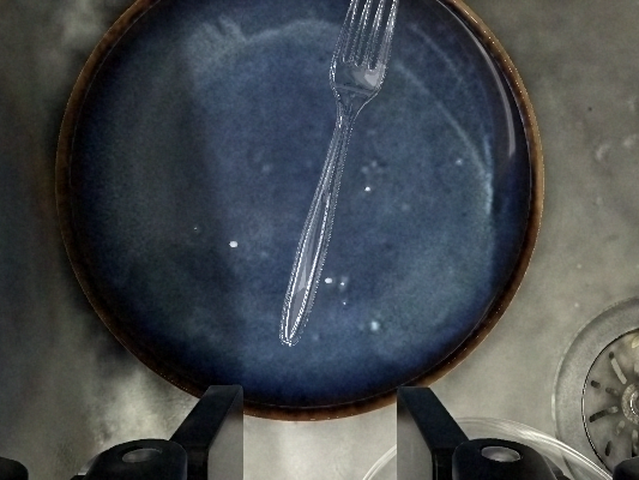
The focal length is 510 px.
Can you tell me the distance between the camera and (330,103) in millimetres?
247

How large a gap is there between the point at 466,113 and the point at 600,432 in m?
0.177

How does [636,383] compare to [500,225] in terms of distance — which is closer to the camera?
[500,225]

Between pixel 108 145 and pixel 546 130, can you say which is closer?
pixel 108 145

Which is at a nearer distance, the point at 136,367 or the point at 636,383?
the point at 136,367

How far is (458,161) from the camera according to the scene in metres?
0.248

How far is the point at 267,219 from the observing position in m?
0.240

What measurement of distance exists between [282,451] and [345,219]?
0.114 m

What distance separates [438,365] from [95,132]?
0.609 ft

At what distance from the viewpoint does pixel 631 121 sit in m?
0.268

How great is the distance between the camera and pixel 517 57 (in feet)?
0.873

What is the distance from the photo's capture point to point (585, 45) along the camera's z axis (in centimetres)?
26.9

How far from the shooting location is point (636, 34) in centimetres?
27.3

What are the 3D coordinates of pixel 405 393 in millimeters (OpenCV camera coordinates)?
(18, 31, 104)

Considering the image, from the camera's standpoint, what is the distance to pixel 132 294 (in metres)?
0.224

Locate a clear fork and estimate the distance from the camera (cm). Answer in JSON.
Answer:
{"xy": [311, 257], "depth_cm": 22.9}

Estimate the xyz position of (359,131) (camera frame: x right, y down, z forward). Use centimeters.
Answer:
(1.9, -5.2, 24.7)

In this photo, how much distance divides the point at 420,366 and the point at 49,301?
0.512ft
